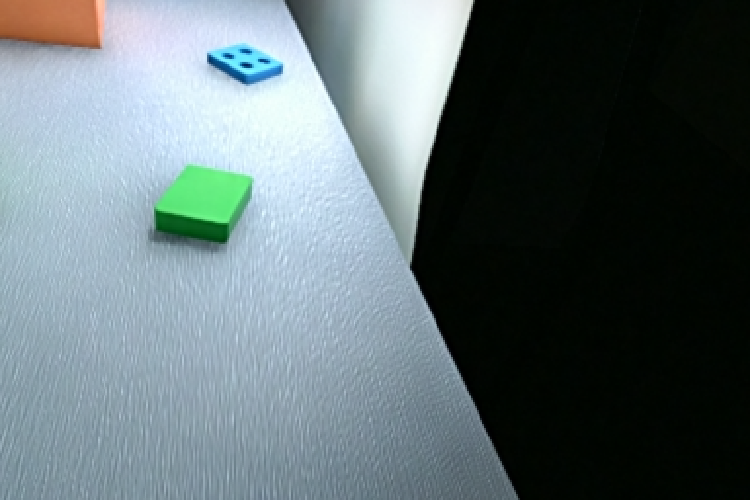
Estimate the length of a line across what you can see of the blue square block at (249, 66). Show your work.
Actual size ~ 5.0 cm
Edges: (215, 49), (273, 78)
Size in the image = sqrt((273 - 215)**2 + (78 - 49)**2) = 65 px
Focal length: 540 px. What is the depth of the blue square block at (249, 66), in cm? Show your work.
Distance from the camera = focal length * actual size / size in the image = 540 * 5.0 / 65 = 41.5 cm
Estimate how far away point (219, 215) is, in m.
0.273
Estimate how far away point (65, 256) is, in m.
0.247
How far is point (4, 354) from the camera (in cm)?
20.5
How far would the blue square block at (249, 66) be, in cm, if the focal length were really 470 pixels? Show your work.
Distance from the camera = focal length * actual size / size in the image = 470 * 5.0 / 65 = 36.2 cm
